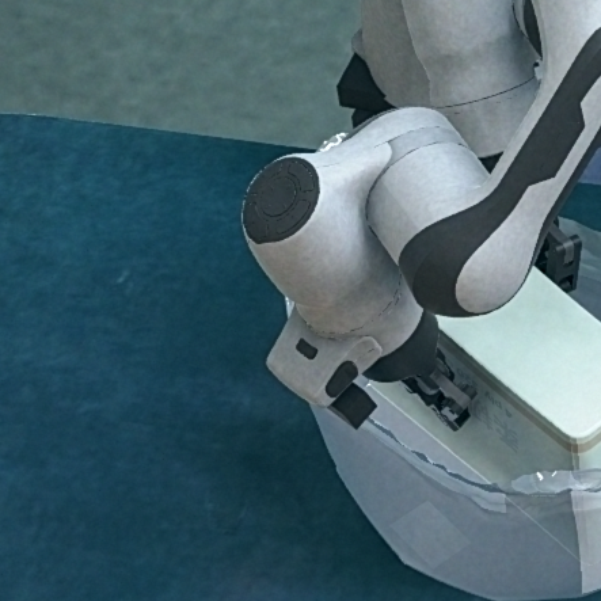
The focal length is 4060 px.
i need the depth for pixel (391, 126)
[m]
Roughly 3.04 m.
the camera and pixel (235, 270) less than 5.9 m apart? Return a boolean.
True
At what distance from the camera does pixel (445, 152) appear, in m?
3.02 m, roughly.
